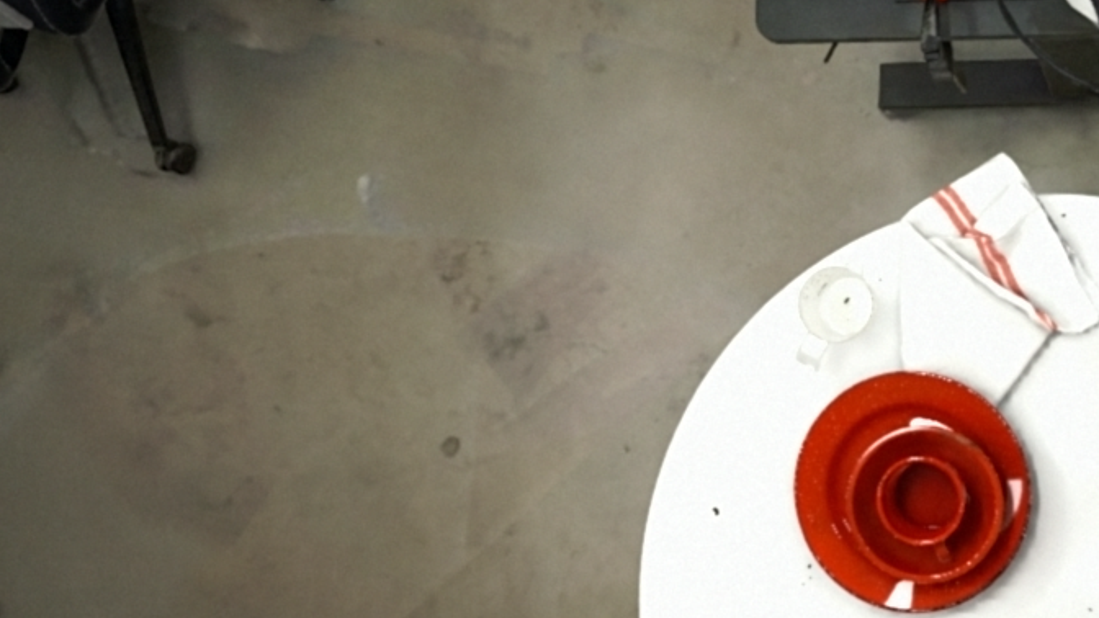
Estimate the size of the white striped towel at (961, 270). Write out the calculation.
True size ~ 21.6 cm
Edges: (917, 204), (1026, 367)
Size in pixels = sqrt((1026 - 917)**2 + (367 - 204)**2) = 196 px
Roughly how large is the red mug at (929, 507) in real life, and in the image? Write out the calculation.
True size ~ 9.2 cm
Edges: (876, 495), (963, 515)
Size in pixels = sqrt((963 - 876)**2 + (515 - 495)**2) = 89 px
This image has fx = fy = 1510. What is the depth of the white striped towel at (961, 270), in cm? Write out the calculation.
Depth = focal length * true size / size in pixels = 1510 * 21.6 / 196 = 166.4 cm
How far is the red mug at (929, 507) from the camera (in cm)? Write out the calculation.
Depth = focal length * true size / size in pixels = 1510 * 9.2 / 89 = 156.1 cm
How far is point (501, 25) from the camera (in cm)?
263.8
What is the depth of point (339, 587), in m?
2.651
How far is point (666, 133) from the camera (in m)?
2.552
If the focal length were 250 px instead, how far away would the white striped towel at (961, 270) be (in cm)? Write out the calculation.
Depth = focal length * true size / size in pixels = 250 * 21.6 / 196 = 27.6 cm
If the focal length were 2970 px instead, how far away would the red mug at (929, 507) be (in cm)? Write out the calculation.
Depth = focal length * true size / size in pixels = 2970 * 9.2 / 89 = 307.0 cm
